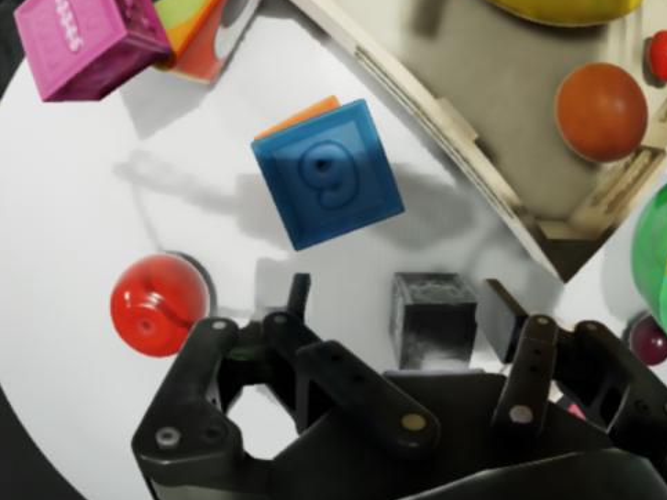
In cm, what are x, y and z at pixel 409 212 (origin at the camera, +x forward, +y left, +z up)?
(28.1, -5.6, 2.8)

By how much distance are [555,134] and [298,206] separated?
0.705ft

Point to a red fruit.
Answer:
(167, 293)

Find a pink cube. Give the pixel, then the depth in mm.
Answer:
[97, 22], 119 mm

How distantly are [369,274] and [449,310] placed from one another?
0.239 feet

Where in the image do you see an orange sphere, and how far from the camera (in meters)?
(619, 108), 0.180 meters

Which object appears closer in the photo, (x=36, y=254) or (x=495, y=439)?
(x=495, y=439)

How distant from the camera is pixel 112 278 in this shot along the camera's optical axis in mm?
302

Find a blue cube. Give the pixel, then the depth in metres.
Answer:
(318,196), 0.170 metres

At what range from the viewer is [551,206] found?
0.893ft

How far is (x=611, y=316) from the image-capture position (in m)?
0.31

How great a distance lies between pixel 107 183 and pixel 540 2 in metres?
0.35

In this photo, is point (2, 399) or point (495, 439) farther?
point (2, 399)

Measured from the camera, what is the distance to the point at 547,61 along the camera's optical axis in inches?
9.23

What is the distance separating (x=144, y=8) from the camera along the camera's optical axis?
0.15 m

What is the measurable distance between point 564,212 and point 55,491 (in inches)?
40.33

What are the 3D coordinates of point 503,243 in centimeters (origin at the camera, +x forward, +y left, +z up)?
(28.9, -13.6, 0.4)

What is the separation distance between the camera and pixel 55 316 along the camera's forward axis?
1.048 ft

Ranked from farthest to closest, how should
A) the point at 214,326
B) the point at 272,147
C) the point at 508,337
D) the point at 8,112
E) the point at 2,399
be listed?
the point at 2,399 > the point at 8,112 > the point at 272,147 > the point at 508,337 > the point at 214,326

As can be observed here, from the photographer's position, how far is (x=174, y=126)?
0.851ft

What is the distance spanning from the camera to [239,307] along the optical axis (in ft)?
1.01
